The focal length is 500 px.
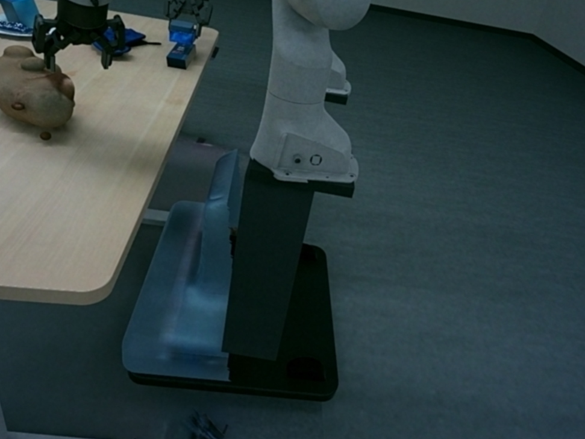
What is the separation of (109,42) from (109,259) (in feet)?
1.38

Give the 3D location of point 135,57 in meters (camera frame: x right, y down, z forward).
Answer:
(-0.444, -0.457, 1.395)

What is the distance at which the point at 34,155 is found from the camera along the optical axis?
34.93 inches

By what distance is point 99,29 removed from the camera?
2.728ft

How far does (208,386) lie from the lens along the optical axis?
133.7 cm

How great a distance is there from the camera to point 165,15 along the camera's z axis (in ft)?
4.60

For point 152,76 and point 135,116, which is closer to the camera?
point 135,116

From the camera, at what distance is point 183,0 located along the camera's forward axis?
4.581 feet

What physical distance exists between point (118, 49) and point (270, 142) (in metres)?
0.32

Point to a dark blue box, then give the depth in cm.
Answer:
(184, 56), 138.9 cm

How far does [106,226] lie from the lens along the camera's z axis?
29.89 inches

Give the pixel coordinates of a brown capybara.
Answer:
(18,90)

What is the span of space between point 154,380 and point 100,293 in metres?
0.74

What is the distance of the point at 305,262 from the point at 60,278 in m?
1.23

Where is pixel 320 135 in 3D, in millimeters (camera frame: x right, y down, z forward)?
(52, -157, 927)

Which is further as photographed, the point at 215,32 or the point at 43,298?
the point at 215,32

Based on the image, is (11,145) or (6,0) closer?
(11,145)

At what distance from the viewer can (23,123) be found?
38.50 inches

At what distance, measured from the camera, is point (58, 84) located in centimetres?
91.6
